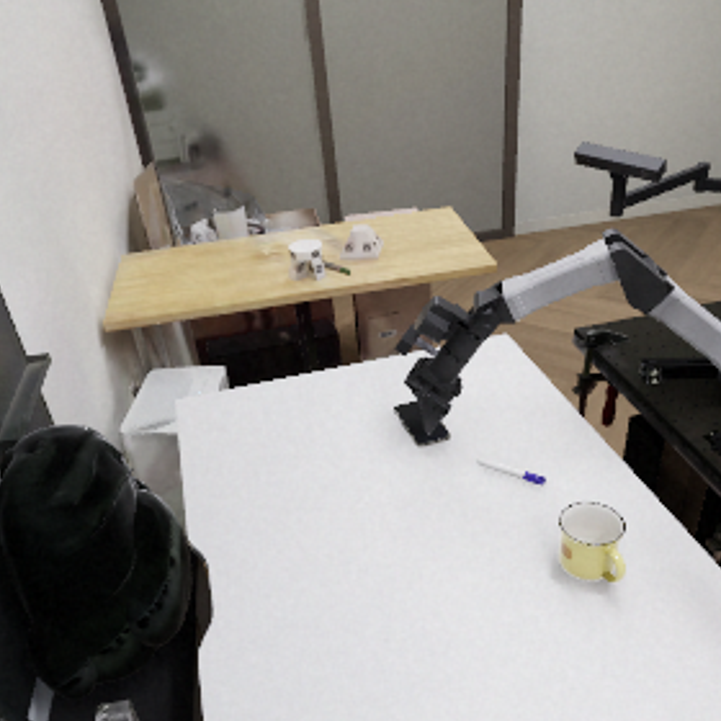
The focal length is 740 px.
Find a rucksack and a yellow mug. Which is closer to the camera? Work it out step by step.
Rucksack: pixel (109, 619), depth ≈ 123.4 cm
Yellow mug: pixel (593, 547), depth ≈ 108.1 cm
Comparison: 108.1 < 123.4
Closer to the camera: yellow mug
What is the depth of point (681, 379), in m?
1.420
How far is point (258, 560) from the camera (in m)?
1.235
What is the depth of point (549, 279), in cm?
123.0
